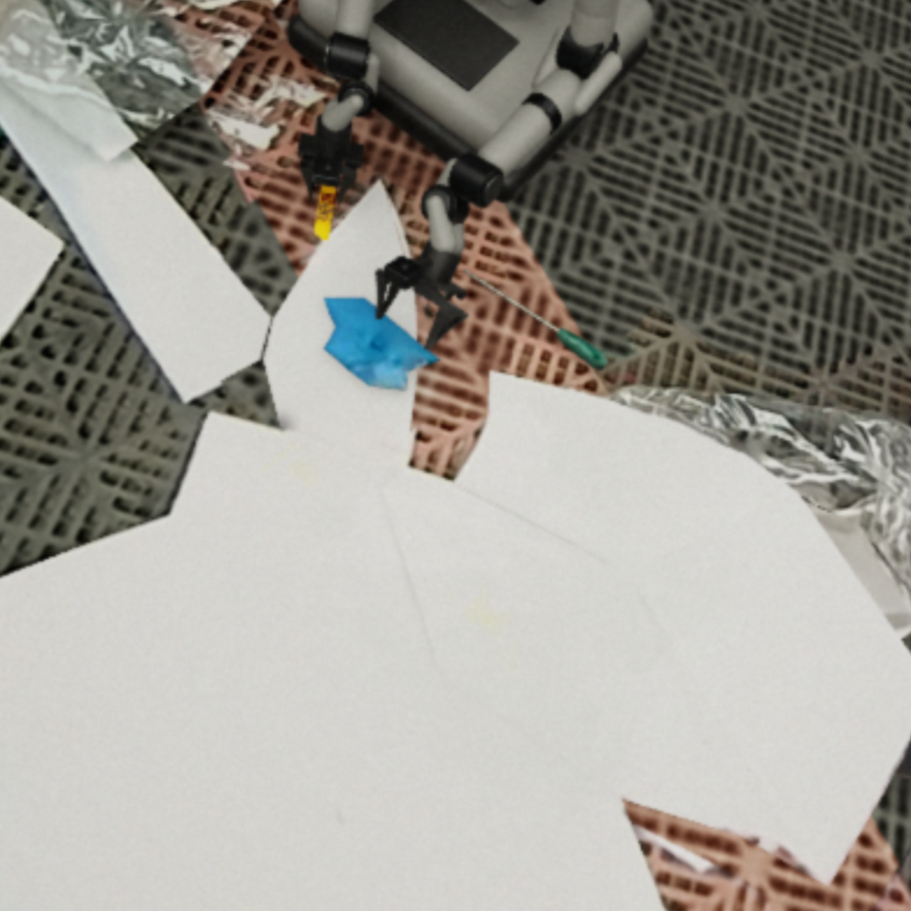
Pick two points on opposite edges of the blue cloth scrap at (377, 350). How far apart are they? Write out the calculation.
True size ≈ 17.3 cm
Endpoints: (326, 308), (407, 375)
Apparent size = sqrt((407 - 326)^2 + (375 - 308)^2) = 105 px
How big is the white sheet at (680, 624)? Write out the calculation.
True size ≈ 78.9 cm
Endpoints: (457, 473), (896, 770)
Apparent size = sqrt((896 - 457)^2 + (770 - 473)^2) = 530 px
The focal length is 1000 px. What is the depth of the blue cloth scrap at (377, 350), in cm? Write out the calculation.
Distance = focal length * true size / apparent size = 1000 * 17.3 / 105 = 164.8 cm
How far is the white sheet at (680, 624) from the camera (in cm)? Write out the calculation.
Distance = focal length * true size / apparent size = 1000 * 78.9 / 530 = 148.9 cm
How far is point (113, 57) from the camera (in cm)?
162.9
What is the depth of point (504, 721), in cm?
146.2
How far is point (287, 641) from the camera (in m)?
1.420
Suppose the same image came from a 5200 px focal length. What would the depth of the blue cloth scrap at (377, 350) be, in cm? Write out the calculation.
Distance = focal length * true size / apparent size = 5200 * 17.3 / 105 = 856.8 cm
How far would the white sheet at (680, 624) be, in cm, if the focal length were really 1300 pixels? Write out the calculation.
Distance = focal length * true size / apparent size = 1300 * 78.9 / 530 = 193.5 cm
